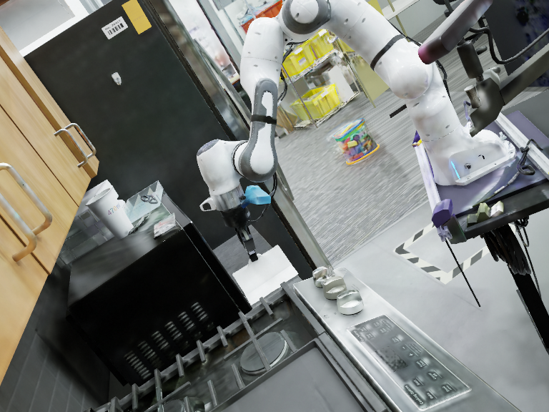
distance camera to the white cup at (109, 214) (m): 1.36
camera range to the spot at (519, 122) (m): 1.51
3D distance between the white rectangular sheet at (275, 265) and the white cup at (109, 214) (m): 0.49
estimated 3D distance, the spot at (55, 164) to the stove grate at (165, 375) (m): 0.53
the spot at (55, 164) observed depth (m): 1.04
